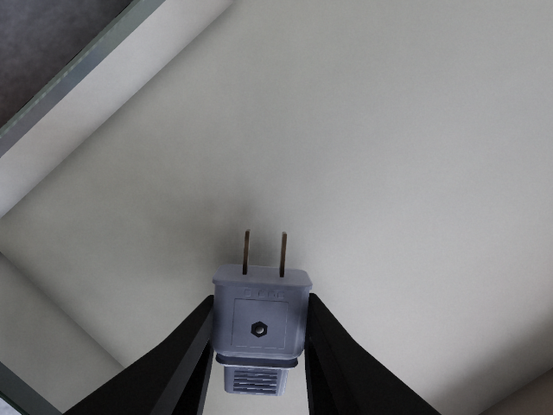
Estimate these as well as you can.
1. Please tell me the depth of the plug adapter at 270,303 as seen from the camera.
97 millimetres, roughly.
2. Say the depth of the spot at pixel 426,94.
115 millimetres, roughly.
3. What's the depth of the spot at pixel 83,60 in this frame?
About 77 millimetres.
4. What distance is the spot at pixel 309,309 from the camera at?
That's 99 millimetres.
